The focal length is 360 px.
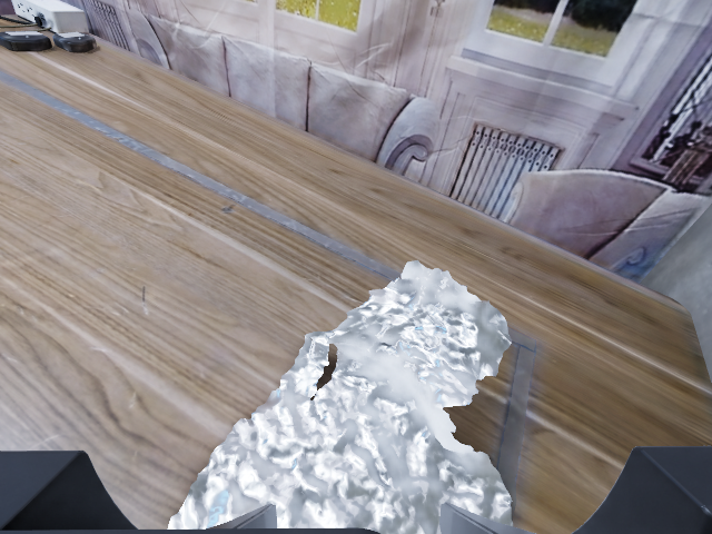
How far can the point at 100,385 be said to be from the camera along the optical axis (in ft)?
0.97

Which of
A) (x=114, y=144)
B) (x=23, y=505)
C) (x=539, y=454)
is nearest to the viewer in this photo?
(x=23, y=505)

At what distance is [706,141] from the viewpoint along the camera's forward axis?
45.6 centimetres

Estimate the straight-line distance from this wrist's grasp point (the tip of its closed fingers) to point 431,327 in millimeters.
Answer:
166

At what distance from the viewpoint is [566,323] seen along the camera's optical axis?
0.47m

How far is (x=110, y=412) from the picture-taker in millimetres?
283

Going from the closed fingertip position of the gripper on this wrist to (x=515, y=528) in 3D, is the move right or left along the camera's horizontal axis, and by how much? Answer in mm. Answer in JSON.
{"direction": "right", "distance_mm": 40}

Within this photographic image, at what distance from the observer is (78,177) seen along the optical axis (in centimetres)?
47.2

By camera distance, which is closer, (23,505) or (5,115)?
(23,505)

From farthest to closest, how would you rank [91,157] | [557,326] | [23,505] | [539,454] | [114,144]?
[114,144] > [91,157] > [557,326] > [539,454] > [23,505]

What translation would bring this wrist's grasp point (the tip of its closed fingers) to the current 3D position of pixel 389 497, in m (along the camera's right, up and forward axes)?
(0.024, -0.078, 0.131)

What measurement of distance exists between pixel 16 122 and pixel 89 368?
0.47 meters

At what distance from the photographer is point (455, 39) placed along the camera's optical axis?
543mm

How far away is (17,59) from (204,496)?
87.0 cm

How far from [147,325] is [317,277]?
183 mm

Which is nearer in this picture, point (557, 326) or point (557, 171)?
point (557, 326)

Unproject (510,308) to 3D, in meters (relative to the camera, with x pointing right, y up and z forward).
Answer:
(0.200, -0.054, 0.466)

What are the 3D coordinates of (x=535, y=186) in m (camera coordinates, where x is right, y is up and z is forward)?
(0.300, 0.135, 0.600)

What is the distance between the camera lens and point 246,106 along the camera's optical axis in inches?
29.01

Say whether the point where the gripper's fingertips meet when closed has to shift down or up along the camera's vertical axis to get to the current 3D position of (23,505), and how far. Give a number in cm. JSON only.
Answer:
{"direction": "up", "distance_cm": 6.9}

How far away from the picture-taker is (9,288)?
1.114 feet

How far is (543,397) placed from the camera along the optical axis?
37.8cm

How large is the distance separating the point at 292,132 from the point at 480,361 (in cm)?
58.3

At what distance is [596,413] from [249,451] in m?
0.35

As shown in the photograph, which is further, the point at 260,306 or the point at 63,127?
the point at 63,127

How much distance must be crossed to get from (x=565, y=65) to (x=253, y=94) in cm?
55.9

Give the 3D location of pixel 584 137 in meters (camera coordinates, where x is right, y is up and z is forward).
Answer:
(0.337, 0.191, 0.531)
